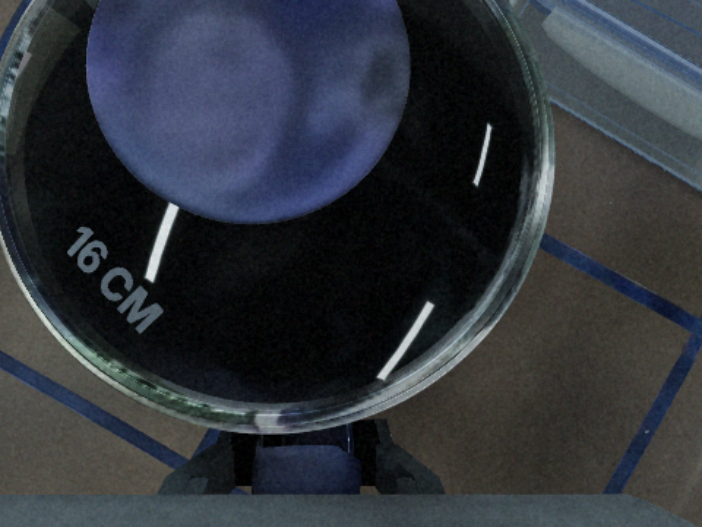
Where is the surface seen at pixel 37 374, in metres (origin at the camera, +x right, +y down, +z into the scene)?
(-0.205, 0.072, 0.232)

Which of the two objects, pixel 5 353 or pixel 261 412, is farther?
pixel 5 353

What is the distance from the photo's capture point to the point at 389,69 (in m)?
0.073

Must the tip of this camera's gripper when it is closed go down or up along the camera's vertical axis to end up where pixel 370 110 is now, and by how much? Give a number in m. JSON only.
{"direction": "up", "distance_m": 0.098}

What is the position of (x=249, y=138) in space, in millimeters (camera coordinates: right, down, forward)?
(-20, -24, 72)

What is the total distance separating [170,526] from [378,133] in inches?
4.06

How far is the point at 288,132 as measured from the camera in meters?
0.072

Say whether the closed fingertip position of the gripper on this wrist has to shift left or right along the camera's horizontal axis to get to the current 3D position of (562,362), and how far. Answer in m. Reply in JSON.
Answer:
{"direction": "right", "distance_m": 0.153}

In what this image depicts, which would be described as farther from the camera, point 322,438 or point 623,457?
point 623,457

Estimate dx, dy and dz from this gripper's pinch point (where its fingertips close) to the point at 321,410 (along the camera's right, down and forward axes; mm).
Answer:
(10, -27, -48)

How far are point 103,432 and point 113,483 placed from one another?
0.034m

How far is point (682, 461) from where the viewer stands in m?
0.260

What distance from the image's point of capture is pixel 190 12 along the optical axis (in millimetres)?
72

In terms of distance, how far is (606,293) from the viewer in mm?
258

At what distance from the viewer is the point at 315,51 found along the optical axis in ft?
0.243

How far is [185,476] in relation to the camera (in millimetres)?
116

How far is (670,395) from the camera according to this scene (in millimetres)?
259

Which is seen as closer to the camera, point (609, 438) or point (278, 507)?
point (278, 507)

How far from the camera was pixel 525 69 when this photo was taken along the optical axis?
0.390 feet

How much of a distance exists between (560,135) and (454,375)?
0.555 feet

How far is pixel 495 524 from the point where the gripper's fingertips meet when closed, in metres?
0.080

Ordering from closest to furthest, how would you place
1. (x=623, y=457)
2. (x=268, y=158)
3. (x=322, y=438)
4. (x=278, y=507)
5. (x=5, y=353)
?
1. (x=268, y=158)
2. (x=278, y=507)
3. (x=322, y=438)
4. (x=5, y=353)
5. (x=623, y=457)

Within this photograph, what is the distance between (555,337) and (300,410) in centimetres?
20.6

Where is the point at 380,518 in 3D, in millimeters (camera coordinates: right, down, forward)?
(7, 64, 96)

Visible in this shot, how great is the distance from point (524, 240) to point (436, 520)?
0.258 ft

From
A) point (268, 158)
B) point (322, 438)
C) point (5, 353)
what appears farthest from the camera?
point (5, 353)

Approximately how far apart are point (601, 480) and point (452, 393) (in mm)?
109
